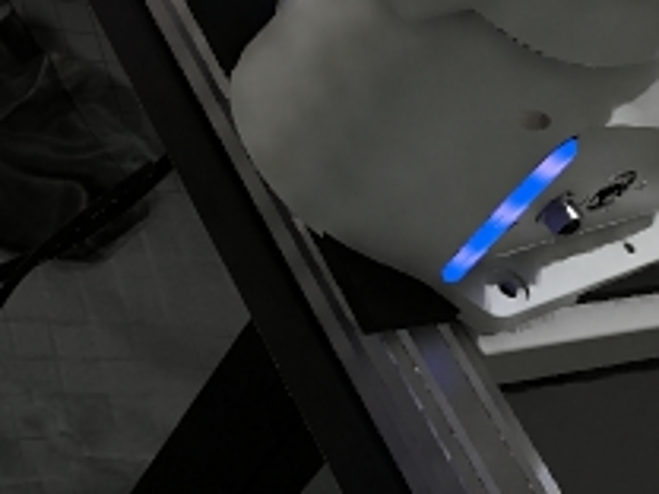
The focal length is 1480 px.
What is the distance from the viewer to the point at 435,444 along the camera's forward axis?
524mm

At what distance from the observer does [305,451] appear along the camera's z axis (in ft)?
2.482

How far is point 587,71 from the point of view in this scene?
1.693ft

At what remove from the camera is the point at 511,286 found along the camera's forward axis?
581 mm

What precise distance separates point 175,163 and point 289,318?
0.101m

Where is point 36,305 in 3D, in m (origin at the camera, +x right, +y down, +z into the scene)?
(-0.339, 0.067, 1.699)

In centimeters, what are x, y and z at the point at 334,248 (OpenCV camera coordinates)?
(0.2, 0.1, 55.3)

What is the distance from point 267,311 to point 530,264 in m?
0.105

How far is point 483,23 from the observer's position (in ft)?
1.653

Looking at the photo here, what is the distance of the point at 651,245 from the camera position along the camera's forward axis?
636 mm

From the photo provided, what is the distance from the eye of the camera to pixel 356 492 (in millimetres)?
553

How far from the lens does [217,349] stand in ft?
5.833

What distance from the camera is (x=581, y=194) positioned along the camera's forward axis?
1.904 feet

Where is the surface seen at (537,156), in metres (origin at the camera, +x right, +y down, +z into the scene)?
(0.072, -0.031, 0.523)
